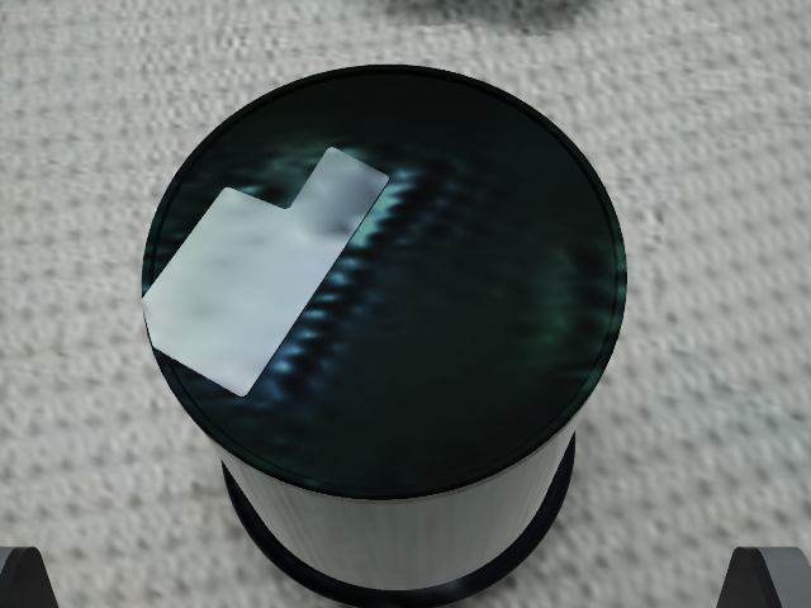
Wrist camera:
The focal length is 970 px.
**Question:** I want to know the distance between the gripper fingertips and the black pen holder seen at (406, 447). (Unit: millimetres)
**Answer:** 24

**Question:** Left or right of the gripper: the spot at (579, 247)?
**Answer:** right

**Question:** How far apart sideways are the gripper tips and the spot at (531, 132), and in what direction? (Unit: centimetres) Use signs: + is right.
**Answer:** 2.5

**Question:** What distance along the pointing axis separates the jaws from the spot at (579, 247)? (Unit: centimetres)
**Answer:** 5.3

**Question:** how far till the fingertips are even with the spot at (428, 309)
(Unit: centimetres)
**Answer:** 4.4

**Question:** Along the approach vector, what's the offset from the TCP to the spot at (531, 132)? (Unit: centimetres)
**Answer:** 7.3

